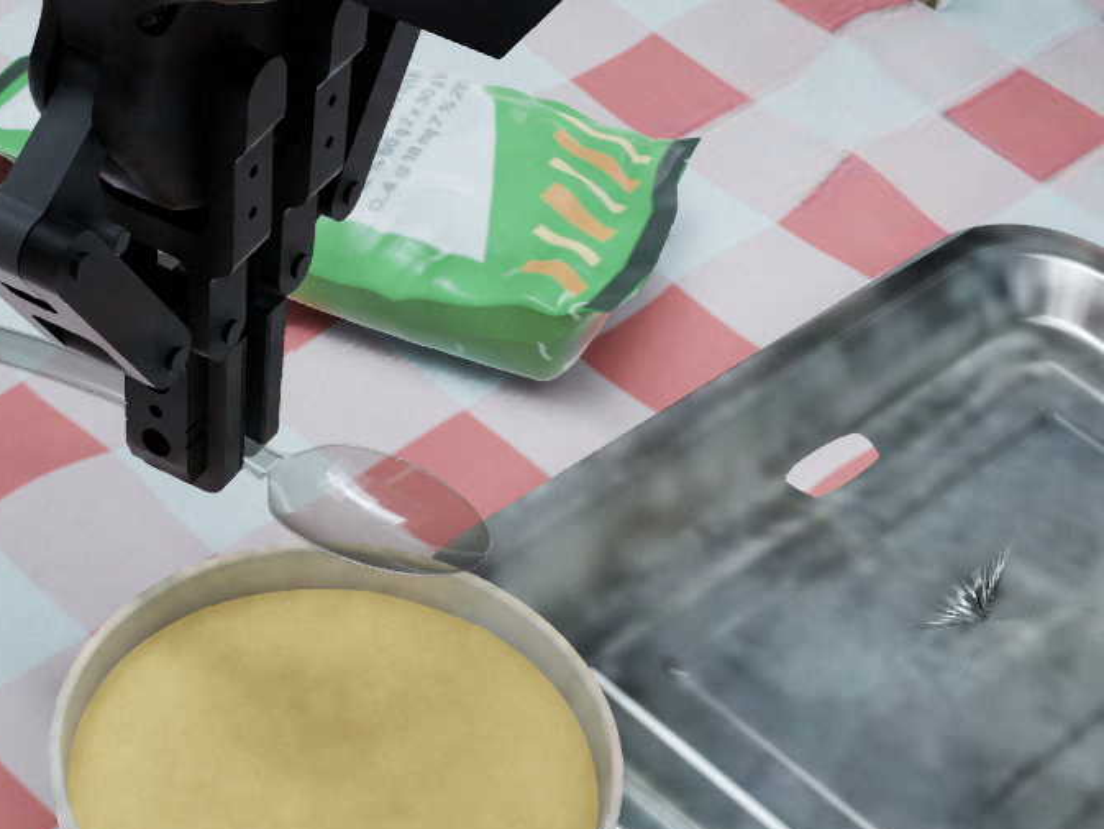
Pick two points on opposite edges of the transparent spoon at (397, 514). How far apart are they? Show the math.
Actual span: about 4.4 cm
Endpoints: (267, 482), (490, 538)
Span in pixels = sqrt((490 - 267)^2 + (538 - 482)^2) = 230 px
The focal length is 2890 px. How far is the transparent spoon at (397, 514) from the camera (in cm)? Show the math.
Distance from the camera = focal length * actual span / span in pixels = 2890 * 4.4 / 230 = 55.3 cm
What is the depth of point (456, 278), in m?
0.72
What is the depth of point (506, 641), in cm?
61.8
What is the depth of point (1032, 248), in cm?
78.1
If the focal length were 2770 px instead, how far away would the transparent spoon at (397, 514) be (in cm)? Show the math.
Distance from the camera = focal length * actual span / span in pixels = 2770 * 4.4 / 230 = 53.0 cm
